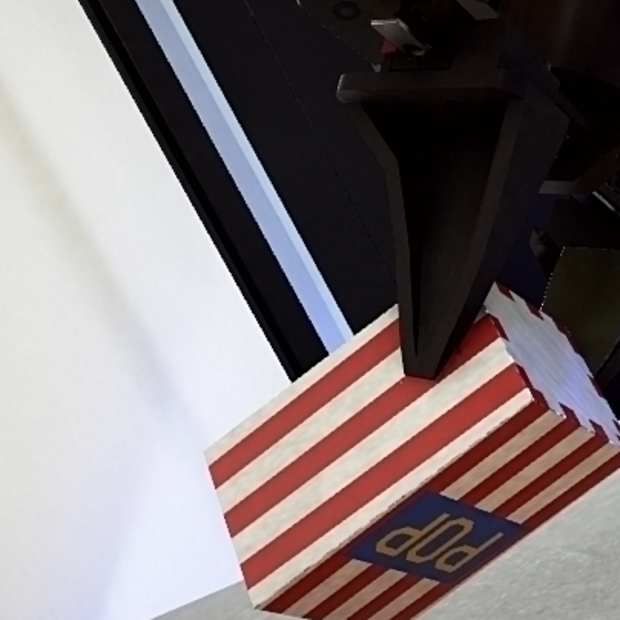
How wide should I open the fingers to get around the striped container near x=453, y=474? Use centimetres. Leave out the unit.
8.2
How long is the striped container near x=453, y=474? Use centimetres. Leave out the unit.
11.9
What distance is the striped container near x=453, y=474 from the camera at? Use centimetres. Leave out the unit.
31.8
